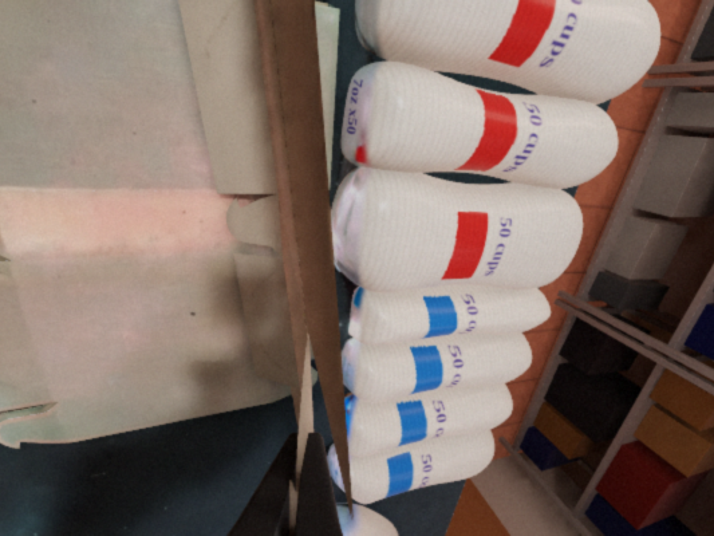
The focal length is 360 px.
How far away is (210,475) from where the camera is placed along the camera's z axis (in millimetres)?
427

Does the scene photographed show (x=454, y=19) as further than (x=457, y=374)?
No

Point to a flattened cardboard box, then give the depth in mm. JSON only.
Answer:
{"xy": [253, 56], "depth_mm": 232}

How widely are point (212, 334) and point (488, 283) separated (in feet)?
0.95

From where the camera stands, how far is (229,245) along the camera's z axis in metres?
0.31

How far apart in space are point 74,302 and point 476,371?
41.0cm

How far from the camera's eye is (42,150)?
9.29 inches

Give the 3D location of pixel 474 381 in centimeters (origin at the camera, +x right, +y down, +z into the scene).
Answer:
(14.2, 13.7, 43.7)

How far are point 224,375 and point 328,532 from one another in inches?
13.27

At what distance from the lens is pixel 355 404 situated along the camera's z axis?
0.42 meters

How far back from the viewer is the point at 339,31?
289 mm

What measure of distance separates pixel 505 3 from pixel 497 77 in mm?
72

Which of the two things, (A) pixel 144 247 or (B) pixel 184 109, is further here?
(A) pixel 144 247

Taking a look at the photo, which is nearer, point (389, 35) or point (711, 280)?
point (389, 35)

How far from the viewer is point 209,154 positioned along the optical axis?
26.6 centimetres

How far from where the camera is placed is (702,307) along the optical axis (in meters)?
1.44

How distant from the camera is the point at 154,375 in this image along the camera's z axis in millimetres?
334

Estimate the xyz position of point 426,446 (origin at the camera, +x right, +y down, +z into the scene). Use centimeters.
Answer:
(9.4, 24.4, 49.0)
